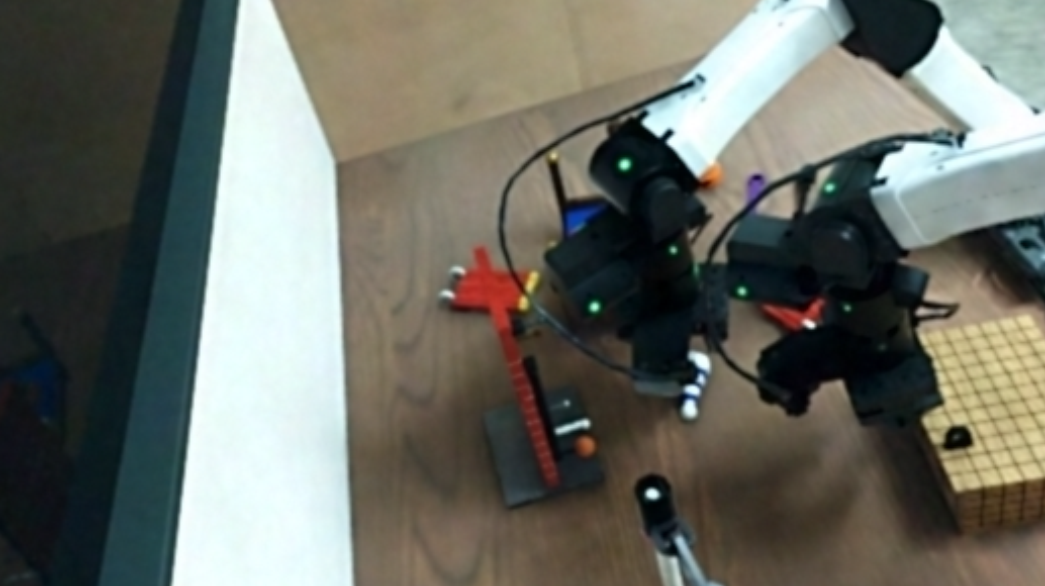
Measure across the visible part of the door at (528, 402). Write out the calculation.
True span ≈ 26.1 cm
Endpoints: (480, 246), (557, 494)
Span in the image = √((557 - 480)² + (494 - 246)²) = 260 px
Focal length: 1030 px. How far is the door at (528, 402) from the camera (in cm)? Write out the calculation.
Distance from the camera = focal length · true span / span in the image = 1030 · 26.1 / 260 = 103.4 cm
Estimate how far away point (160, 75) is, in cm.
97.0
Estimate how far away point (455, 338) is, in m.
1.24
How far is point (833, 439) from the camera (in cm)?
99.3
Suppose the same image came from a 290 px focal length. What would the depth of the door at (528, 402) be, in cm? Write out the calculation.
Distance from the camera = focal length · true span / span in the image = 290 · 26.1 / 260 = 29.1 cm
